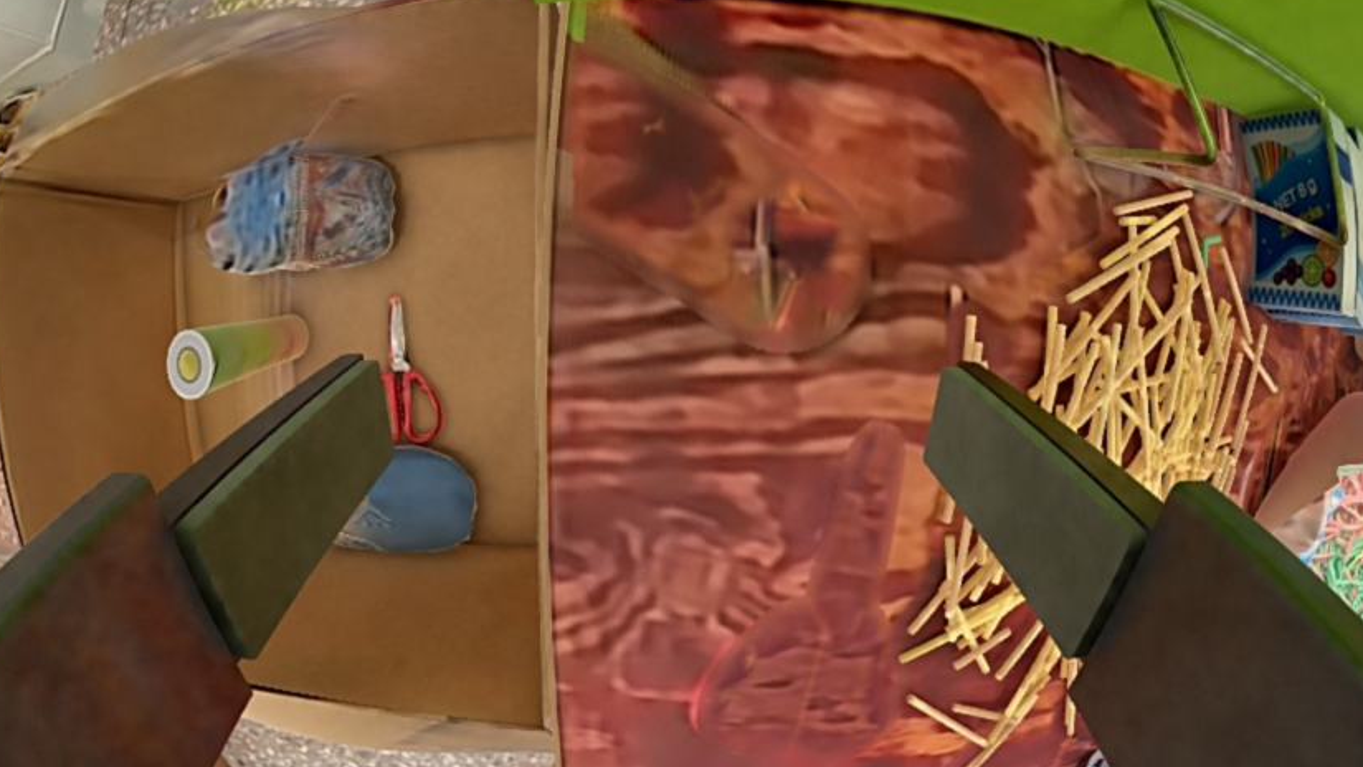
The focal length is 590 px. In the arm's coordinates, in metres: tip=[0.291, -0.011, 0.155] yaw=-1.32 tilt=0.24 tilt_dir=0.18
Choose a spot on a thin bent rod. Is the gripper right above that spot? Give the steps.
Thin bent rod: at (1201, 161)
Going straight down, the gripper lands at: (650, 352)
Offset right in the picture ≈ 0.201 m
Offset up in the picture ≈ 0.090 m
Picture right, in the arm's axes = (cos(yaw), sin(yaw)) = (cos(-1.32), sin(-1.32)) = (0.248, -0.969)
Picture up, in the arm's axes = (-sin(yaw), cos(yaw)) = (0.969, 0.248)
Move = offset right · picture right + offset up · picture up = 0.201 · (0.248, -0.969) + 0.090 · (0.969, 0.248) = (0.137, -0.172) m
New position = tip + move = (0.291, -0.011) + (0.137, -0.172) = (0.428, -0.183) m
Length of the move = √(0.137² + (-0.172)²) = 0.220 m
Lined up (within 0.02 m)? 0.220 ≥ 0.02, so no
